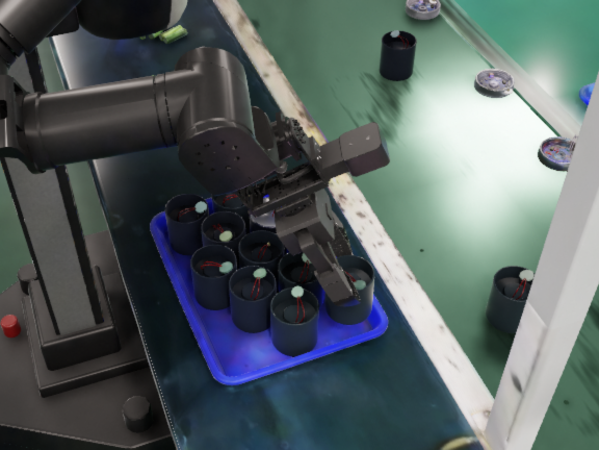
Give me the range from the camera to the black cylinder at [209, 275]. Reply in plain English.
It's roughly 45 inches from the lens.
Camera distance of the post at [594, 171]? Reply in plain English.
Looks like 27 inches.
How far is the post at [594, 171] away from the point at [538, 323]? Reply in plain English.
8 inches or so.
Estimate how far from the lens the point at [36, 372] is. Reply in plain English.
64 inches.
What's the depth of the point at [26, 63] in this frame? Reply in plain English.
Depth: 46 inches.
From this vantage point, how far off is the point at [162, 194]? Reply in plain English.
That's 52 inches.
